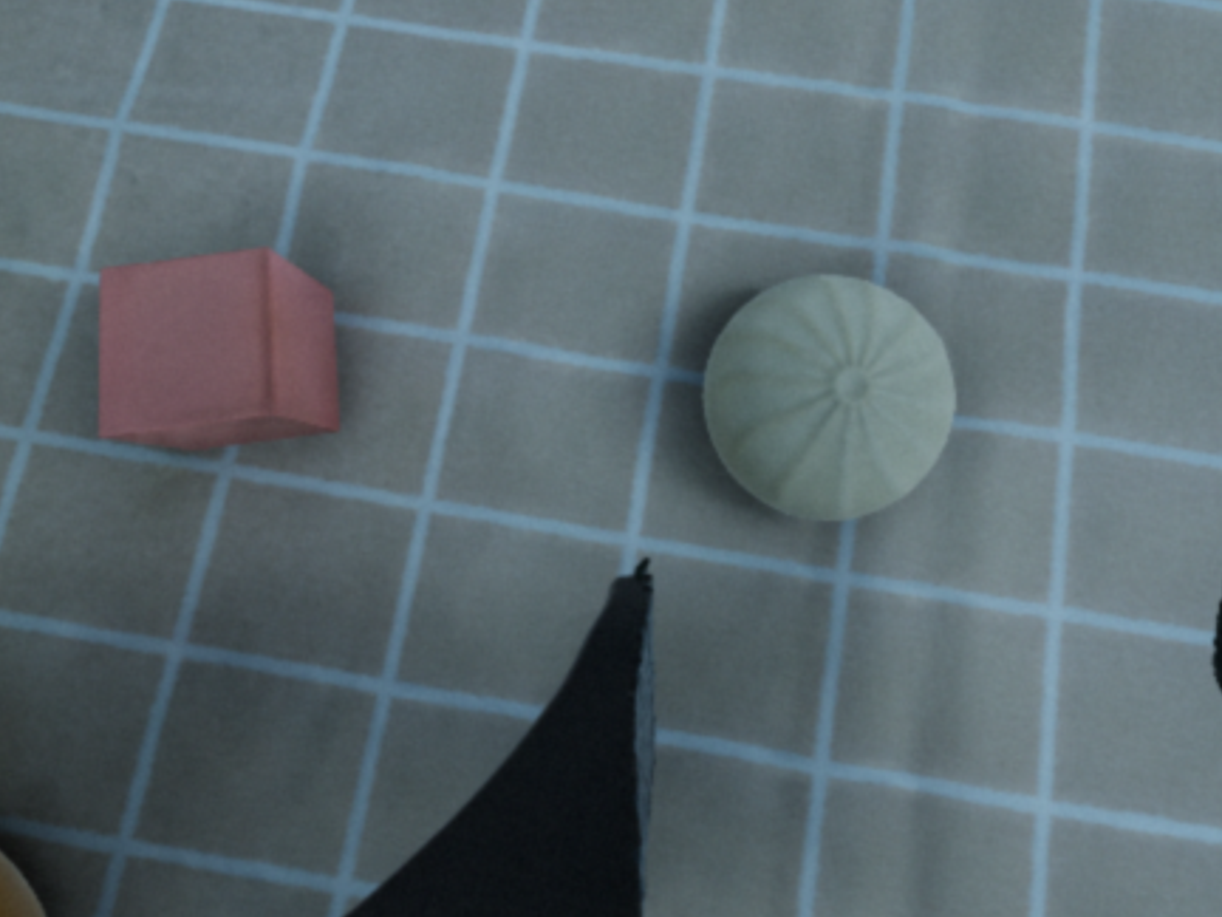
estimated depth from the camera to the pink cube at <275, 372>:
0.158 metres
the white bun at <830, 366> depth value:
0.150 metres
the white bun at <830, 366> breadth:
0.049 metres
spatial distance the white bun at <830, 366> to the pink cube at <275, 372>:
0.106 metres
